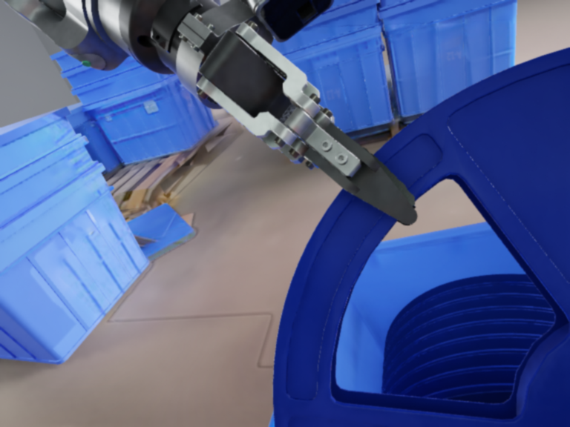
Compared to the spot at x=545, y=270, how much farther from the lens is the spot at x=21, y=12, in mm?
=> 94
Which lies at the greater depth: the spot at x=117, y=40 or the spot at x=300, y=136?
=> spot at x=117, y=40
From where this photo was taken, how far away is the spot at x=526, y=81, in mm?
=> 159
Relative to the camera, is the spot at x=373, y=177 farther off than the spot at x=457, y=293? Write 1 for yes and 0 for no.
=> 0
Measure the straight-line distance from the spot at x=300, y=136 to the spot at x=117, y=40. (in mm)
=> 146
